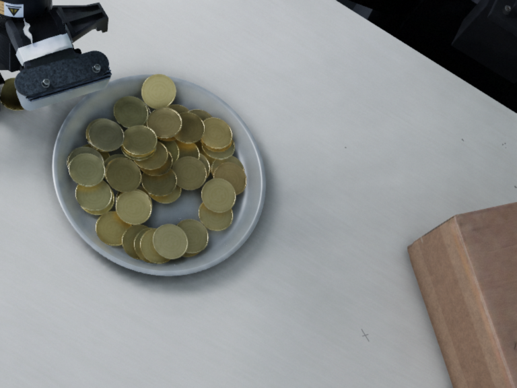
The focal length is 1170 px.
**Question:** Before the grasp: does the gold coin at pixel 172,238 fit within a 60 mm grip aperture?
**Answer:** Yes.

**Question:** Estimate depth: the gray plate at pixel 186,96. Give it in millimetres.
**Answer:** 1132

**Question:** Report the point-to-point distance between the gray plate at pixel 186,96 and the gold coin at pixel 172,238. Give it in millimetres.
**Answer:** 148

